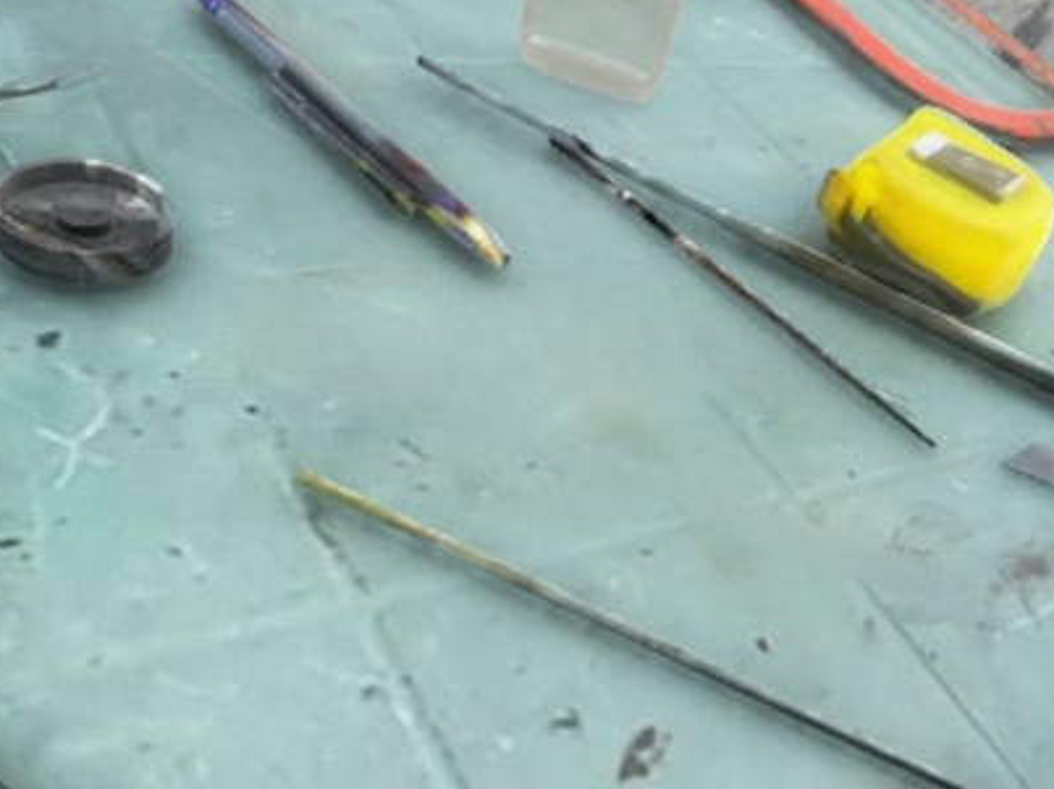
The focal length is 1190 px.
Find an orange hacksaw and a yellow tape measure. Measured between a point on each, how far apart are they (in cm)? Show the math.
Orange hacksaw: pixel (858, 45), depth ≈ 45.9 cm
Yellow tape measure: pixel (971, 247), depth ≈ 32.5 cm
Difference in the image plane ≈ 11.3 cm
Depth difference = 45.9 − 32.5 = 13.4 cm
Straight-line distance = √(difference in the image plane² + depth difference²) = √(11.3² + 13.4²) = 17.5 cm
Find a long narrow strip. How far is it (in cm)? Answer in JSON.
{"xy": [336, 108], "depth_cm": 31.7}
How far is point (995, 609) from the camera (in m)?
0.26
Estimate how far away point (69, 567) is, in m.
0.20
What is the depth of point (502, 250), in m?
0.29
